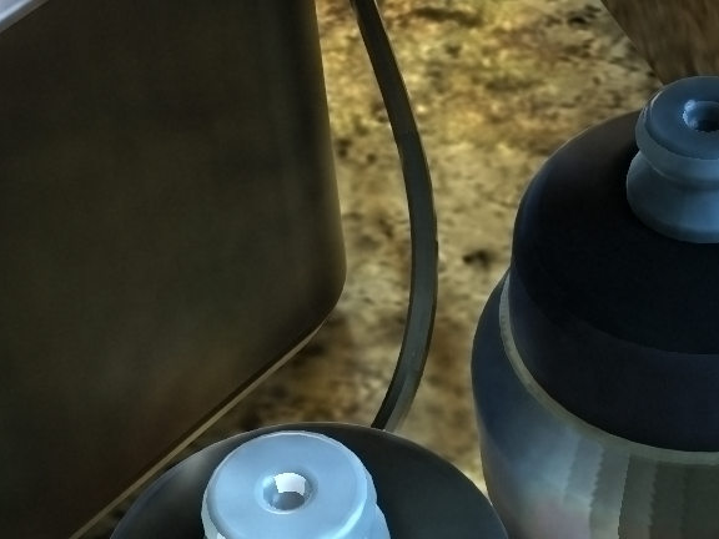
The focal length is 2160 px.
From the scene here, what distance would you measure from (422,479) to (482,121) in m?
0.384

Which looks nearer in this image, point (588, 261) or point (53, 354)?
point (588, 261)

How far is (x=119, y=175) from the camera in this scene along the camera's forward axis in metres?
0.525

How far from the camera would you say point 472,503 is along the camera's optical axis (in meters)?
0.340

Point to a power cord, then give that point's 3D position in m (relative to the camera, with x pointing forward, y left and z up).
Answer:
(418,326), at (0.594, -0.016, -0.016)

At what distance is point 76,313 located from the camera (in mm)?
537

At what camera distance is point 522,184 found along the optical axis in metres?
0.692

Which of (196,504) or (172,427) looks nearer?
(196,504)

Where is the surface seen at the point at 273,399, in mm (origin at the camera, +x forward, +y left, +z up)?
(635, 25, -38)

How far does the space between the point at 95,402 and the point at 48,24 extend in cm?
11.7

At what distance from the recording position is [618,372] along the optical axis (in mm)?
323

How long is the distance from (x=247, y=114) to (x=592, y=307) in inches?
9.57

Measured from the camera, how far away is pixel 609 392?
327mm

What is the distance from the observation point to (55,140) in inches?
19.77

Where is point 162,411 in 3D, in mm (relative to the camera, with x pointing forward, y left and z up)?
(584, 53, -38)

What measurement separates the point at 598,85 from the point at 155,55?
0.244 m

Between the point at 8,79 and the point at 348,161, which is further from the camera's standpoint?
the point at 348,161

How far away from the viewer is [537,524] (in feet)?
1.153
